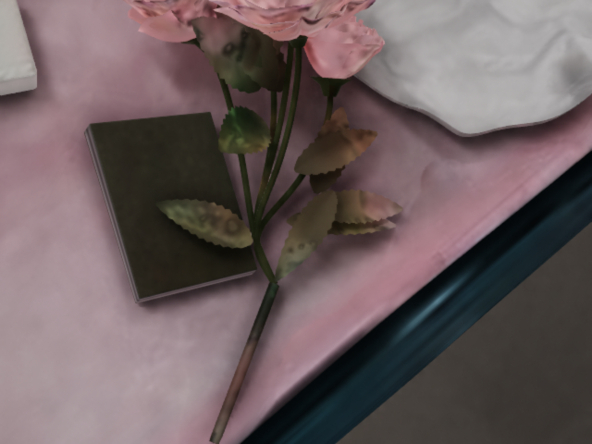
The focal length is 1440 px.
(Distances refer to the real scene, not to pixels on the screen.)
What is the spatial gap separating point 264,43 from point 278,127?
0.046m

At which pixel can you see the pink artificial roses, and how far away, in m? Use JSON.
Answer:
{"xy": [241, 27], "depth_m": 0.719}

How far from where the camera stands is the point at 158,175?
0.741m

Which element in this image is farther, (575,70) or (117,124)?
(575,70)

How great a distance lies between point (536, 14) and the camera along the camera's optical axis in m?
0.830

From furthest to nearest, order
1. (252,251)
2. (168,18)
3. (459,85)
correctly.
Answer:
(459,85) → (252,251) → (168,18)

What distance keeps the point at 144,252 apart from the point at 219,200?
0.049 metres

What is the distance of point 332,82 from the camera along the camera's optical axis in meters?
0.769

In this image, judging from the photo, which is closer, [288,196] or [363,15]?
[288,196]

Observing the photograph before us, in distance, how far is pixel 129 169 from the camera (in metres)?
0.737

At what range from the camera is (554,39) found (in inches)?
32.08

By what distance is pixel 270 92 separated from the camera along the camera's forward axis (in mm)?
770

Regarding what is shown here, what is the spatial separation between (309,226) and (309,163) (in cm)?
3.6

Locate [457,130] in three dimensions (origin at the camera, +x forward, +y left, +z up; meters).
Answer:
(0.791, -0.089, 0.050)

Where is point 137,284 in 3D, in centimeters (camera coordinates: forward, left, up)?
(72.5, 8.0, -3.2)

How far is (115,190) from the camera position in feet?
2.403

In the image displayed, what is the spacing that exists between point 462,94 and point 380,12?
2.63 inches

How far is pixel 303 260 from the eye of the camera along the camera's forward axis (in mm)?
739
